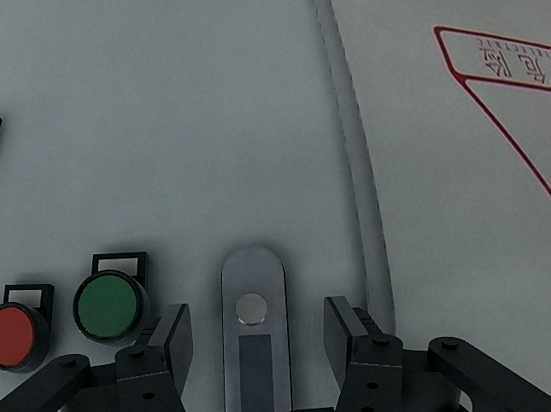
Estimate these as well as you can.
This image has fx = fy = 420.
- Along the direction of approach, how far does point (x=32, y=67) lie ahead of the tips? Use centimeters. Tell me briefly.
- The gripper's remaining advance to be level with point (x=32, y=67) is 11.3 centimeters.
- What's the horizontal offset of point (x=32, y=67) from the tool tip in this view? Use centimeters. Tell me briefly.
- In the left-right direction, point (x=32, y=67) is displaced from the claw by 14.4 centimeters left.
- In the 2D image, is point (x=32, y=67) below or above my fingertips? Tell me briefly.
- Point (x=32, y=67) appears above the fingertips in the 2D image.
